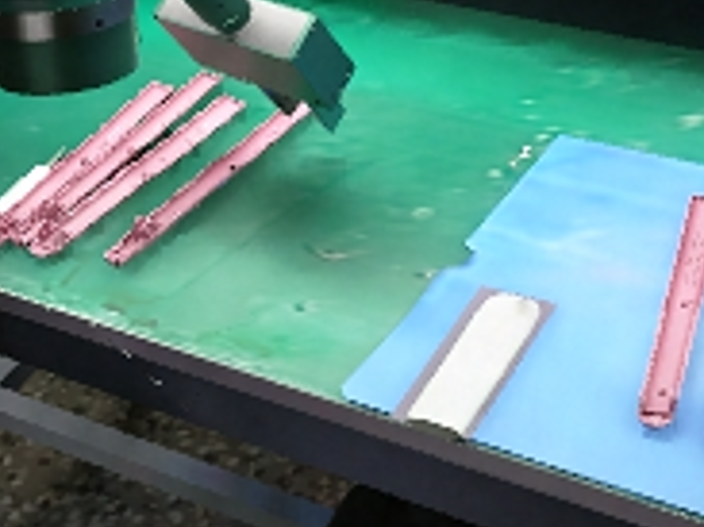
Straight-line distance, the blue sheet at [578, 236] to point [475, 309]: 0.12 metres.
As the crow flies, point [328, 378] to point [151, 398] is 0.21 metres.
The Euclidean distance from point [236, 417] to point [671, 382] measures 0.37 metres.
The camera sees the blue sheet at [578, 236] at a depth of 1.54 metres.
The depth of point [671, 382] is 1.39 metres.
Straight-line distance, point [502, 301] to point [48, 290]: 0.40 metres.
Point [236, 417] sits 1.53 metres from the camera.
